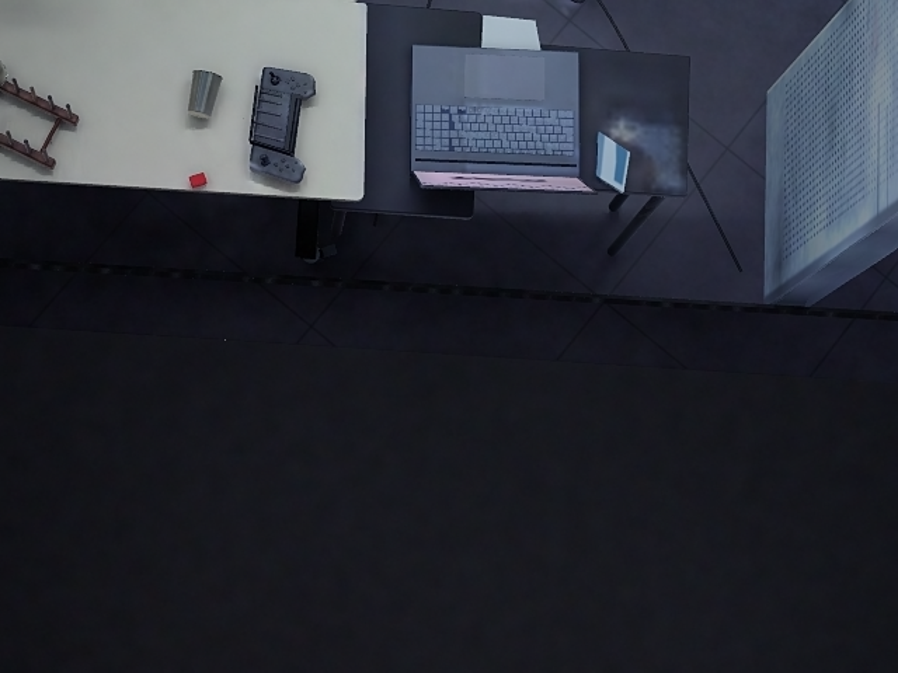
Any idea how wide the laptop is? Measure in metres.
Somewhere near 0.35 meters.
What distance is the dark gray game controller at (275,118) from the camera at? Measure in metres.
The dark gray game controller at (275,118) sits about 3.73 meters away.
